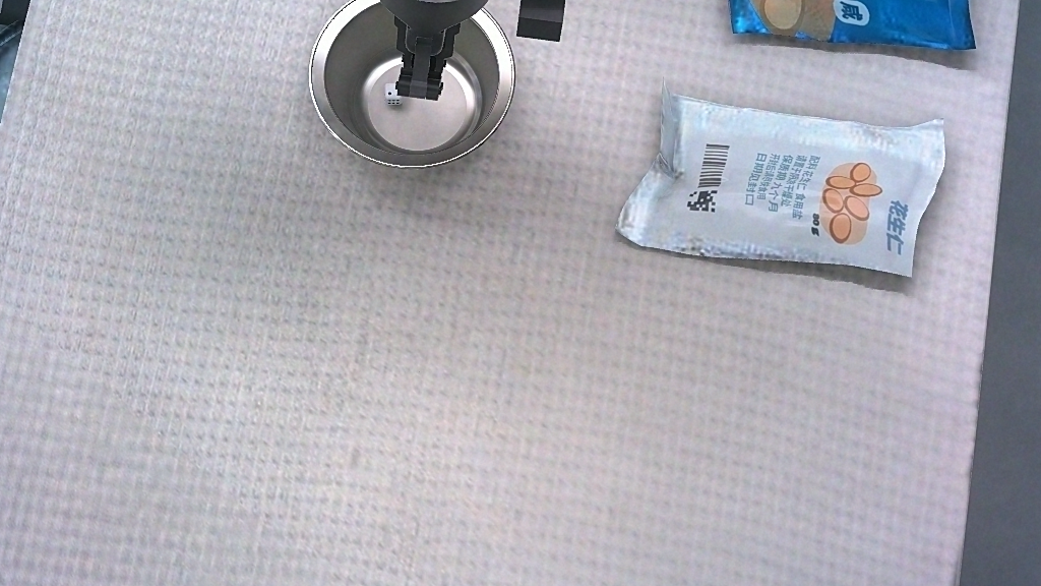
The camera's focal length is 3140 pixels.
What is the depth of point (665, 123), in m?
1.976
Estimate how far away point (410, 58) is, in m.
1.886
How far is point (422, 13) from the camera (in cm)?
179.5
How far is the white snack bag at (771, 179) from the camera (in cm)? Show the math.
True size ≈ 17.5 cm
Endpoints: (653, 162), (929, 203)
Apparent size = √((929 − 653)² + (203 − 162)²) = 279 px
Depth = focal length × true size ÷ apparent size = 3140 × 17.5 ÷ 279 = 197.0 cm
